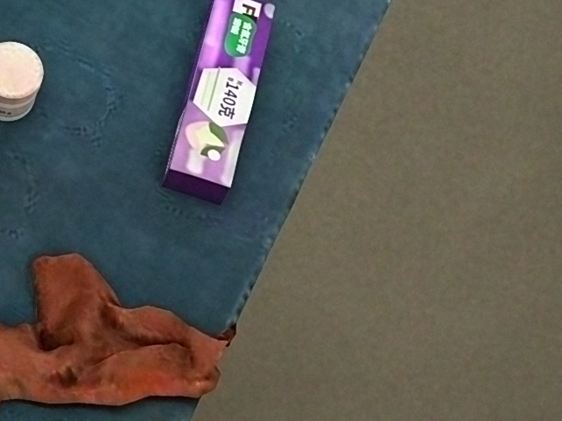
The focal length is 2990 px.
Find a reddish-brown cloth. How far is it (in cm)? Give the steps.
Location: (70, 325)
Opposite edges: (89, 261), (95, 403)
Span in pixels = sqrt((95 - 89)^2 + (403 - 261)^2) = 142 px
True span ≈ 12.6 cm
Depth = focal length * true span / span in pixels = 2990 * 12.6 / 142 = 265.3 cm
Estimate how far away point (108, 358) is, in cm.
251.3
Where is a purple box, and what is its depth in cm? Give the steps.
Location: (228, 111)
Opposite edges: (187, 87), (251, 104)
Span in pixels = sqrt((251 - 187)^2 + (104 - 87)^2) = 66 px
True span ≈ 6.0 cm
Depth = focal length * true span / span in pixels = 2990 * 6.0 / 66 = 271.8 cm
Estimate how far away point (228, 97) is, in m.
2.635
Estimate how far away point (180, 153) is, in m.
2.601
